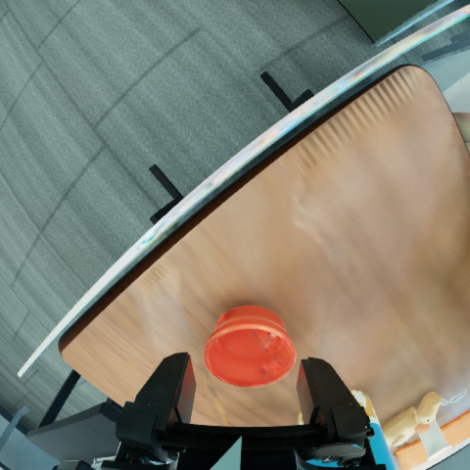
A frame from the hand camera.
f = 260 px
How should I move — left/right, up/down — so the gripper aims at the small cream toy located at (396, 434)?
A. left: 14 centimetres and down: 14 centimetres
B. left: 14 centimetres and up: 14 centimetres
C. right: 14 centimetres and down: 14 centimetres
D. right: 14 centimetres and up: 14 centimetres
C. right: 14 centimetres and down: 14 centimetres
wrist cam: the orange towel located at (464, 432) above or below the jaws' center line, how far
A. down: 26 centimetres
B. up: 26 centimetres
A. down: 26 centimetres
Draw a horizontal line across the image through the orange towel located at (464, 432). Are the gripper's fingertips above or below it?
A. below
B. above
B. above
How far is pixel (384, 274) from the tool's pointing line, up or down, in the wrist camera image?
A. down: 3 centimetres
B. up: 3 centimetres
B. up: 3 centimetres
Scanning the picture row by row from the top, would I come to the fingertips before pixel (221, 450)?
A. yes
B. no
A. yes
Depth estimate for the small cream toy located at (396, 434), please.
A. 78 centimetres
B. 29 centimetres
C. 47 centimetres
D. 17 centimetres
D. 17 centimetres
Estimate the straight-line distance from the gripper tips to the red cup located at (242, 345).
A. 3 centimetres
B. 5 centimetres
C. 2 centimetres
A. 3 centimetres
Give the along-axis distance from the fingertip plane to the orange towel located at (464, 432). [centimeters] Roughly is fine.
2 centimetres.
